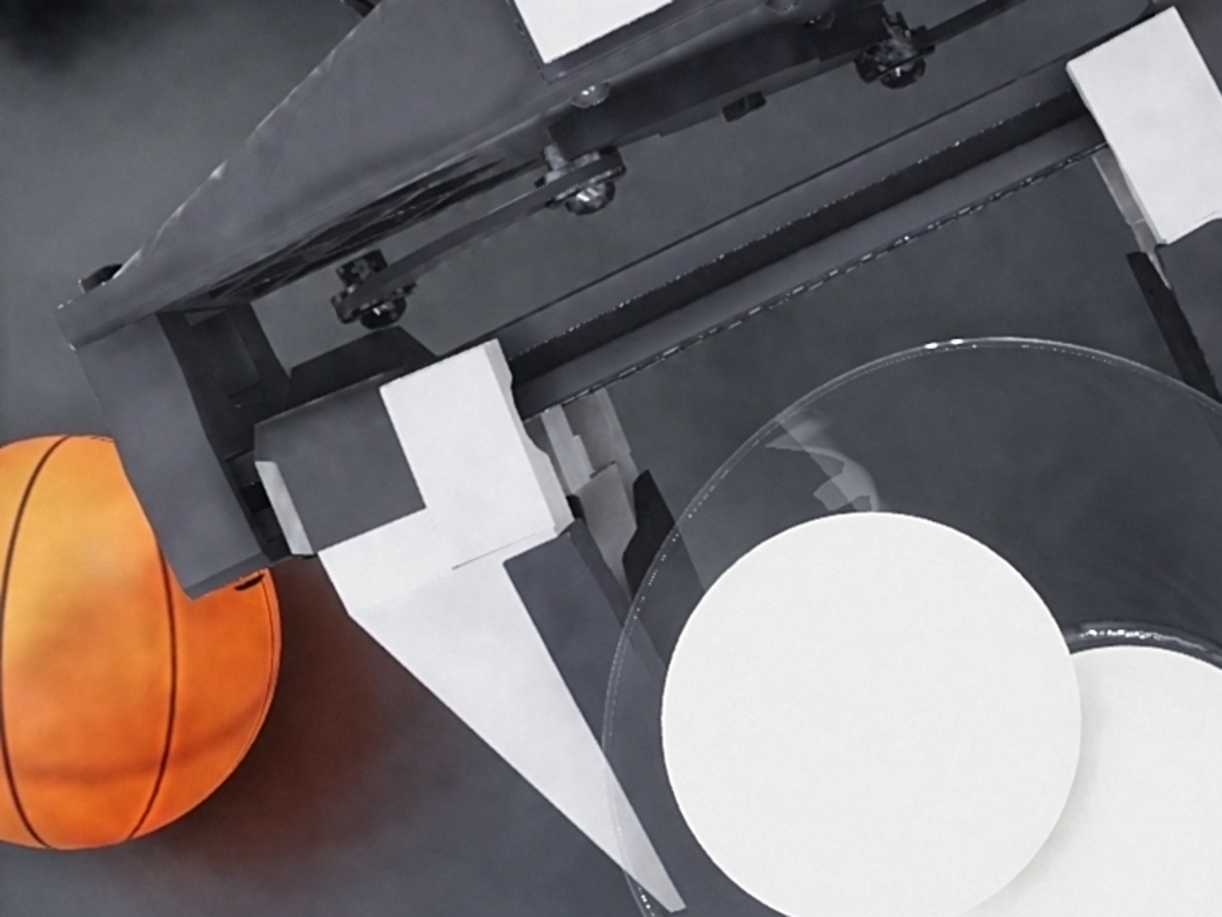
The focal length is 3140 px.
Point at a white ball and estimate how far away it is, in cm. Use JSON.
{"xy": [807, 746], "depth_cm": 27.7}
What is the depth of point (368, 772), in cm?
50.8
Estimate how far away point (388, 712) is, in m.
0.510
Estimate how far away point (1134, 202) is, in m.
0.368
